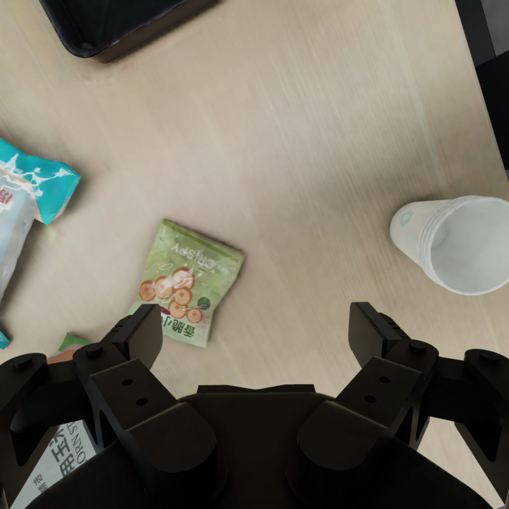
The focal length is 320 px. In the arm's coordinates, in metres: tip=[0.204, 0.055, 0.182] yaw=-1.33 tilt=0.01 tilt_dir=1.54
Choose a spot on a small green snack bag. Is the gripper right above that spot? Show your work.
Small green snack bag: at (190, 260)
Where the gripper would land: (256, 239)
Offset right in the picture ≈ -0.065 m
Offset up in the picture ≈ -0.015 m
Picture right, in the arm's axes = (cos(yaw), sin(yaw)) = (cos(-1.33), sin(-1.33)) = (0.238, -0.971)
Picture up, in the arm's axes = (-sin(yaw), cos(yaw)) = (0.971, 0.238)
Move = offset right × picture right + offset up × picture up = -0.065 × (0.238, -0.971) + (-0.015) × (0.971, 0.238) = (-0.030, 0.060) m
New position = tip + move = (0.204, 0.055) + (-0.030, 0.060) = (0.174, 0.115) m
Distance to move = √((-0.030)² + 0.060²) = 0.067 m
Lined up (within 0.02 m)? 0.067 ≥ 0.02, so no
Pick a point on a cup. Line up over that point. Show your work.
Cup: at (466, 229)
Where the gripper would land: (256, 239)
Offset right in the picture ≈ 0.190 m
Offset up in the picture ≈ 0.016 m
Picture right, in the arm's axes = (cos(yaw), sin(yaw)) = (cos(-1.33), sin(-1.33)) = (0.238, -0.971)
Picture up, in the arm's axes = (-sin(yaw), cos(yaw)) = (0.971, 0.238)
Move = offset right × picture right + offset up × picture up = 0.190 × (0.238, -0.971) + 0.016 × (0.971, 0.238) = (0.061, -0.181) m
New position = tip + move = (0.204, 0.055) + (0.061, -0.181) = (0.265, -0.126) m
Distance to move = √(0.061² + (-0.181)²) = 0.191 m
Lined up before moving (within 0.02 m)? 0.191 ≥ 0.02, so no
